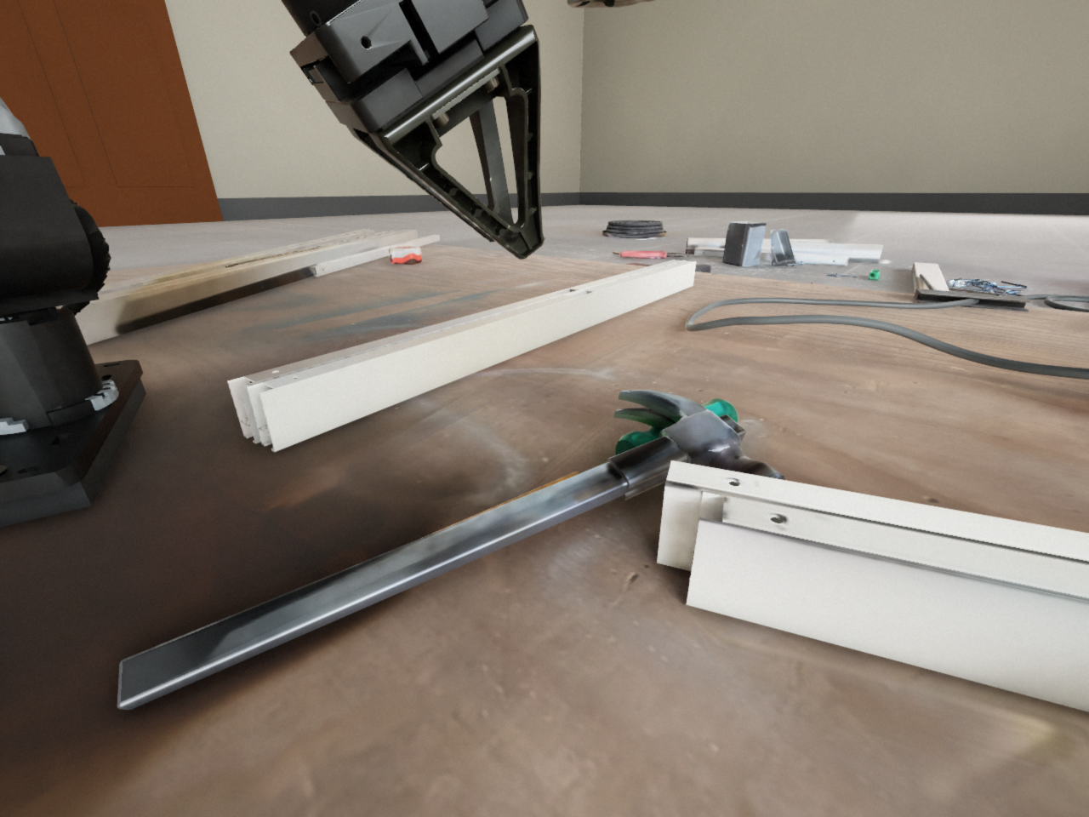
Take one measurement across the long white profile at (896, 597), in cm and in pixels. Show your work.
Physical span ≈ 4.7 cm
Endpoints: (885, 657), (909, 530)
Span in the image = √((909 − 885)² + (657 − 530)²) = 129 px
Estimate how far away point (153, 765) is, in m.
0.142
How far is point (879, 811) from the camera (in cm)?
13.0
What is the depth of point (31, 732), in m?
0.151
